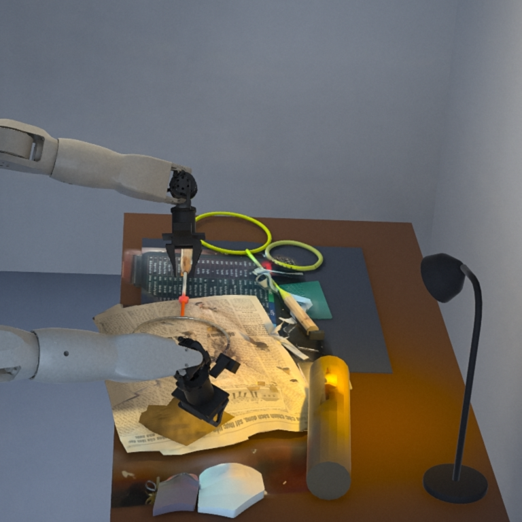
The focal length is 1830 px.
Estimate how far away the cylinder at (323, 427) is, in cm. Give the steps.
Actual size ~ 8.6 cm
Opposite edges: (308, 427), (350, 427)
Size in the image = 350 - 308 = 42 px
Distance = focal length * actual size / size in the image = 1830 * 8.6 / 42 = 374.7 cm
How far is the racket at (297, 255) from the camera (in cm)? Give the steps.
Actual size ~ 15.1 cm
Opposite edges: (265, 248), (322, 262)
Size in the image = sqrt((322 - 265)**2 + (262 - 248)**2) = 59 px
Distance = focal length * actual size / size in the image = 1830 * 15.1 / 59 = 468.4 cm
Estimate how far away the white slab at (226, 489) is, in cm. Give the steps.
Actual size ~ 12.7 cm
Opposite edges: (199, 488), (264, 491)
Size in the image = sqrt((264 - 199)**2 + (491 - 488)**2) = 65 px
Distance = focal length * actual size / size in the image = 1830 * 12.7 / 65 = 357.6 cm
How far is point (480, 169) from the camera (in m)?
5.691
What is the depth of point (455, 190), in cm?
610.4
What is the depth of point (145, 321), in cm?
418.9
